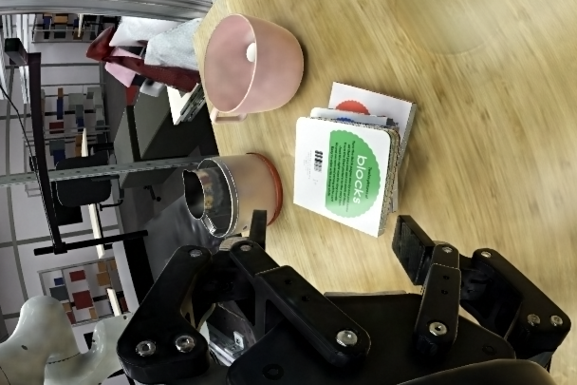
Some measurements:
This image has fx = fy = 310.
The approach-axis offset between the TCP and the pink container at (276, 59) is 20 cm.
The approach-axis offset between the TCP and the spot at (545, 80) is 4 cm.
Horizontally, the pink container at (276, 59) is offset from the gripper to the left.
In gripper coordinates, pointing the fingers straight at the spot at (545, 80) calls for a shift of 19 cm right and 9 cm up.
